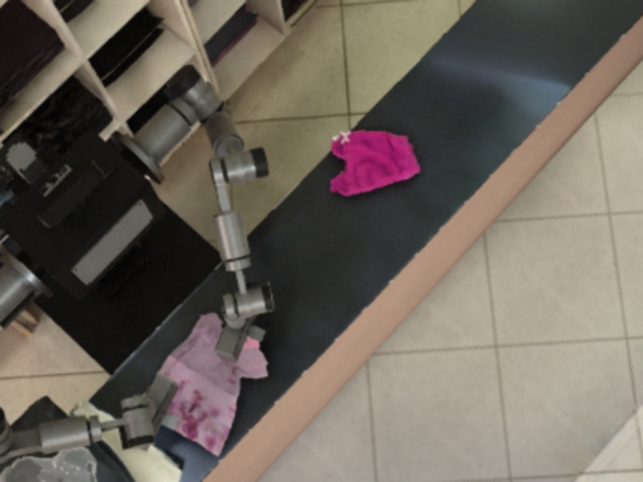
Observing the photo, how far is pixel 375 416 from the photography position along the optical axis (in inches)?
137.38

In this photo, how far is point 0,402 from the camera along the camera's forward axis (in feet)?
11.670

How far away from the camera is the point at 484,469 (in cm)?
343.2

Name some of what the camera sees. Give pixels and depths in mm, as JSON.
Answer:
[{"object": "magenta garment", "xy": [368, 166], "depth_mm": 2618}]

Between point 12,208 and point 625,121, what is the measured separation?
2.280 meters

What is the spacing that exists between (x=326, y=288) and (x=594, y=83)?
111.9cm

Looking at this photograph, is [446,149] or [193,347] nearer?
[193,347]

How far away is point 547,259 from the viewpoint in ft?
11.827

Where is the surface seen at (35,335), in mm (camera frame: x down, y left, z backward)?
(320, 972, -3613)

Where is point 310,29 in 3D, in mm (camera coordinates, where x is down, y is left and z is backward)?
(-766, 38, -3865)

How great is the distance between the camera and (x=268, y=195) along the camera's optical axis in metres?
3.707

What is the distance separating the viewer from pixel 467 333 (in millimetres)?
3549

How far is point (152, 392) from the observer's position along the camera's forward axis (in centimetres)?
228.6

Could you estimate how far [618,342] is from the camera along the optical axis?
3.525 m

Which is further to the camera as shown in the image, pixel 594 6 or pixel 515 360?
pixel 515 360

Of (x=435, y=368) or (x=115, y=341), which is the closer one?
(x=115, y=341)

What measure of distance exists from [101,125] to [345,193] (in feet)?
2.796

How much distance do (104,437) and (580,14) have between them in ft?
5.165
